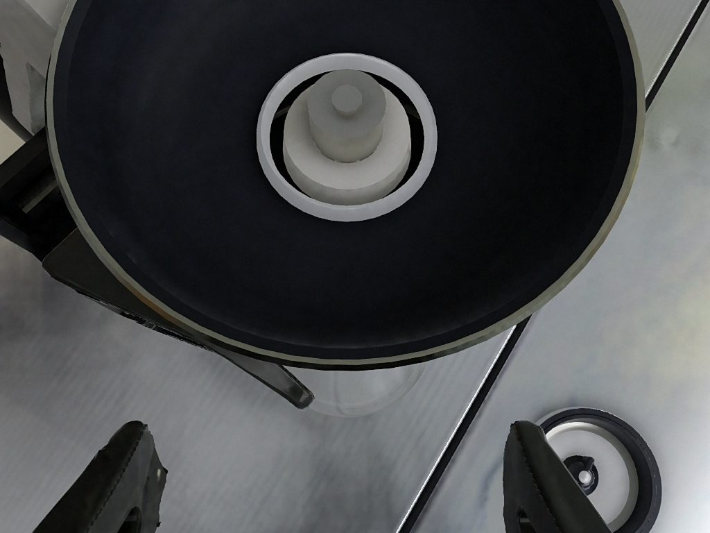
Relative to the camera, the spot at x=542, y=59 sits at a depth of 7 cm.
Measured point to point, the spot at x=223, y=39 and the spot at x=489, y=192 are 4 cm apart.
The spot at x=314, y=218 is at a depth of 7 cm.
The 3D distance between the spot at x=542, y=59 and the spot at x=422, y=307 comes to 4 cm.
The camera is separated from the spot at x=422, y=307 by 7 cm.
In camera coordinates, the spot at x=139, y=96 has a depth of 7 cm.
